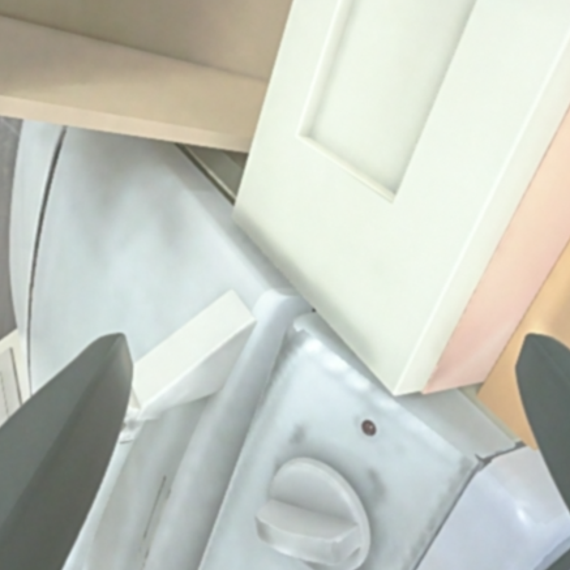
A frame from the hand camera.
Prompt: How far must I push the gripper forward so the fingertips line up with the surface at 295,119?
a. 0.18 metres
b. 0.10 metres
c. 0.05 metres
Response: a

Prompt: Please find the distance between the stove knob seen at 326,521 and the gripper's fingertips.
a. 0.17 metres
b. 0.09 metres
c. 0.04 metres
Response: a

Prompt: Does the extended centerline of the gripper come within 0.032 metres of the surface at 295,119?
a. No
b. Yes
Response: b

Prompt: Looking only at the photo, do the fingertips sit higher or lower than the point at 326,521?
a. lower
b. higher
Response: b

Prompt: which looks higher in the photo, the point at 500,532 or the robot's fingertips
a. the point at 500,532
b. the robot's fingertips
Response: b

